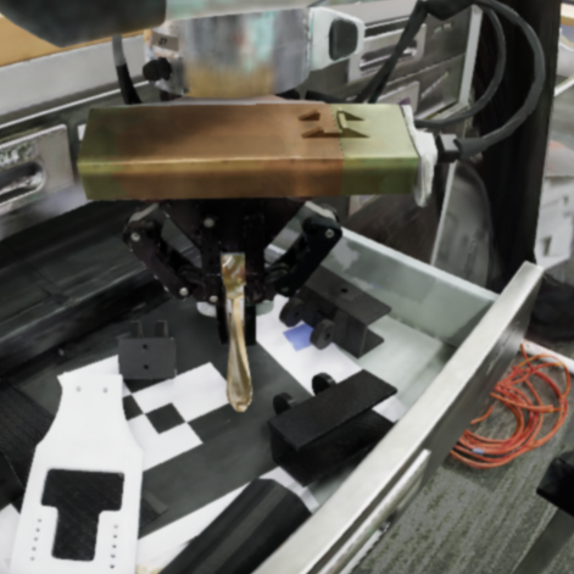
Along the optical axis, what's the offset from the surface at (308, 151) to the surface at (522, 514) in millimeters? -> 835
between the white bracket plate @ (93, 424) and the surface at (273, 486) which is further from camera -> white bracket plate @ (93, 424)
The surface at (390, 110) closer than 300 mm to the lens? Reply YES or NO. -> YES
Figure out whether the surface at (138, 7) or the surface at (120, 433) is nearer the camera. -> surface at (138, 7)
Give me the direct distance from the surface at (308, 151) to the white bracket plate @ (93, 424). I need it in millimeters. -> 235
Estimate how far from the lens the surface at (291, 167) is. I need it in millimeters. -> 215
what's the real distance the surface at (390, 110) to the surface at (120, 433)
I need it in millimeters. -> 253
